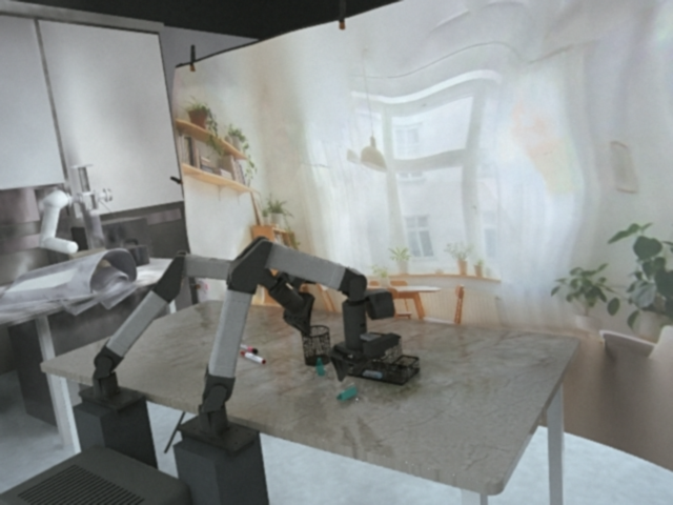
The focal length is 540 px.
the spot at pixel (533, 375) / the black mesh desk organizer at (403, 375) distance = 1.1 ft
nearest pick (the black mesh pen cup at (324, 359), the spot at pixel (265, 316)) = The black mesh pen cup at (324, 359)
nearer to lens (the spot at pixel (449, 207) / the black mesh desk organizer at (403, 375)) = The black mesh desk organizer at (403, 375)
Distance (the black mesh pen cup at (324, 359), the spot at pixel (659, 182)) = 3.2 ft
dist the spot at pixel (500, 347) to the spot at pixel (265, 316) = 3.1 ft
distance from the spot at pixel (383, 234) to the spot at pixel (394, 96) = 1.5 ft
